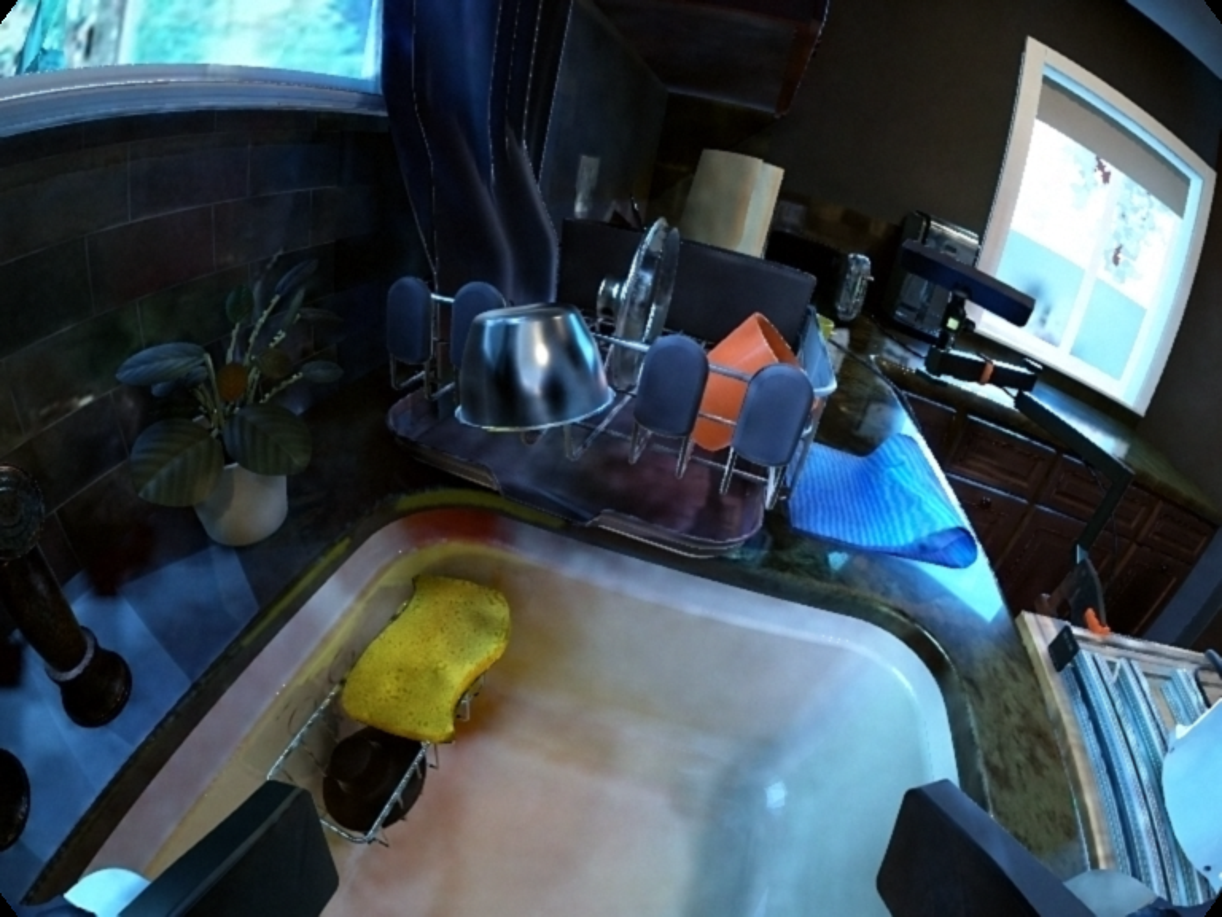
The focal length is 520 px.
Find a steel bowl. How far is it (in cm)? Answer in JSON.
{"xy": [546, 365], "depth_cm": 24.4}
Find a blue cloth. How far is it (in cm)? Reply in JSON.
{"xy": [893, 491], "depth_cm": 42.4}
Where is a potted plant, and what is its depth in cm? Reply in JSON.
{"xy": [171, 457], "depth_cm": 18.3}
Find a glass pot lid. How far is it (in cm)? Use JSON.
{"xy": [618, 295], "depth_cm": 40.8}
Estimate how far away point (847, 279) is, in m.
1.060
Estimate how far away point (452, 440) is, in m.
0.388
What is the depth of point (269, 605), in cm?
23.2
